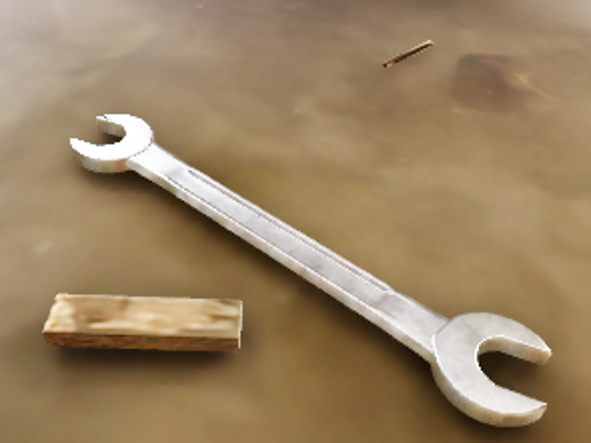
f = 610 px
How far is the brown wooden block at x=91, y=313 located from the silver open end wrench at x=353, y=285 (mm)? Digits only.
83
How far is the point at x=231, y=341 located from the point at x=513, y=339 (mm)? Digits only.
85
How far is the point at x=451, y=323 located from the point at x=277, y=233 (mm)? Digits only.
67
